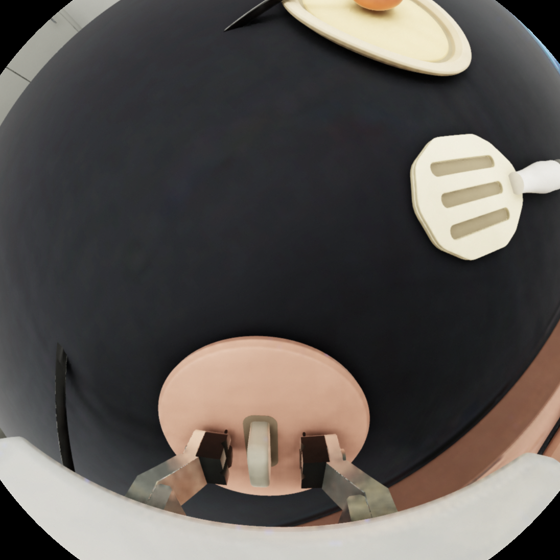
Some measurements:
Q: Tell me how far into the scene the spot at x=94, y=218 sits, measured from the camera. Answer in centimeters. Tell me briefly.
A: Approximately 9.3 cm.
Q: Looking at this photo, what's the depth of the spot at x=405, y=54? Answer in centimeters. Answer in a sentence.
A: It's roughly 7.7 cm from the lens.
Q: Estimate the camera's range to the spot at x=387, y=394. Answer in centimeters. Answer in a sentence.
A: The spot at x=387, y=394 sits about 10.3 cm away.
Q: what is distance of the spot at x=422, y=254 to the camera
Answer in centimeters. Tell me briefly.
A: About 9.5 cm.
